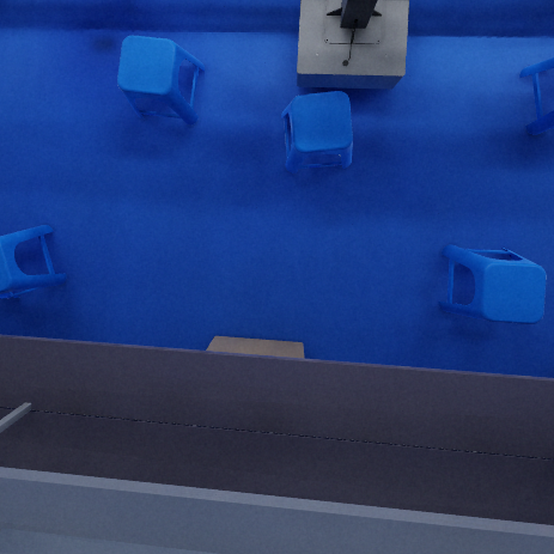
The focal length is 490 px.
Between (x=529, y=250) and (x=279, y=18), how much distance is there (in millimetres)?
1769

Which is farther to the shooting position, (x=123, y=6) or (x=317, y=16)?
(x=123, y=6)

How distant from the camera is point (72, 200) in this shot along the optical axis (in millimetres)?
2627

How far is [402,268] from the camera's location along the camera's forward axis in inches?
103.48

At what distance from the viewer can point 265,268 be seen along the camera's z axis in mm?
2647

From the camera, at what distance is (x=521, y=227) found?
2587mm

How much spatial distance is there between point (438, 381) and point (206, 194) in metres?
1.452

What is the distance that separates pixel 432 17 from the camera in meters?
2.461

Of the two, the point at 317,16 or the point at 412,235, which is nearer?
the point at 317,16

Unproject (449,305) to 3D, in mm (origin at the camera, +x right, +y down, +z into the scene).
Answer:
(844, 131, 2516)

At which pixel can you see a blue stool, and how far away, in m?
(158, 66), 2.090 m

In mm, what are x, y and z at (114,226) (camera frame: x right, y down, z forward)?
(-901, -281, 2639)

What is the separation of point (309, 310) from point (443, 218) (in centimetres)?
84.6

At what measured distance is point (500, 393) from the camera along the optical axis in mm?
1928

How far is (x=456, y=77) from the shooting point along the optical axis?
8.193ft

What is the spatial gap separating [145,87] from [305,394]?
4.859 feet

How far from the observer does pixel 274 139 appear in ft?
8.394

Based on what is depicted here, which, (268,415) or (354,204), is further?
(354,204)
